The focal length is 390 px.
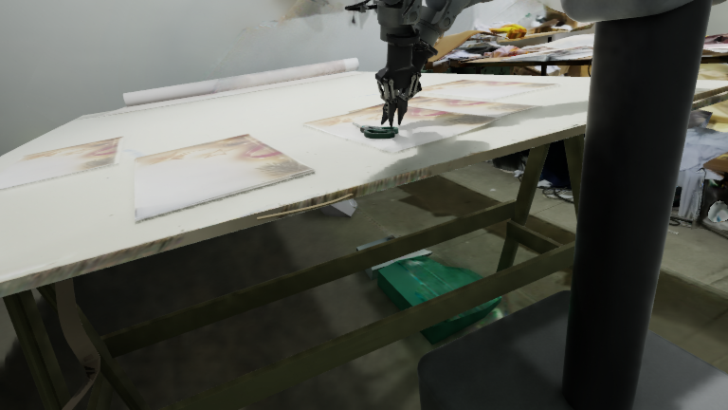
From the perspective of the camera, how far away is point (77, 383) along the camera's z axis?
55.21 inches

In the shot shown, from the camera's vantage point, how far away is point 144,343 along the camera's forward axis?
978mm

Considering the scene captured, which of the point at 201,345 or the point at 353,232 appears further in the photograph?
the point at 353,232

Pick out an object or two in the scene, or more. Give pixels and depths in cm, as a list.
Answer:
- green handled scissors [388, 131]: 83.4 cm

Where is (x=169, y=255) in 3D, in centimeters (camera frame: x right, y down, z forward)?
(-113.1, 29.5, 225.8)

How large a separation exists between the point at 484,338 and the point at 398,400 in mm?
356

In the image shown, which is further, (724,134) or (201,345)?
(724,134)

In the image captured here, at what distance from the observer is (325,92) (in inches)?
72.68

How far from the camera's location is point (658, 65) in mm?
509

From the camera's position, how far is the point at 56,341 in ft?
5.42

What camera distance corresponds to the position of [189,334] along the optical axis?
158.1cm

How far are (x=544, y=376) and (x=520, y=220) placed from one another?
0.60m

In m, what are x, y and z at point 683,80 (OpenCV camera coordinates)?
(0.423, -0.165, 0.514)

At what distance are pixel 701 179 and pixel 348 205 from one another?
181.8cm

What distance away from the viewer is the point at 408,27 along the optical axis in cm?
70.7

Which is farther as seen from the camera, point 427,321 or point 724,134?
point 724,134

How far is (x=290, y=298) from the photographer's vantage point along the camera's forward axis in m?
1.72

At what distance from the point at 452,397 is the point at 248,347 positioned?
2.882ft
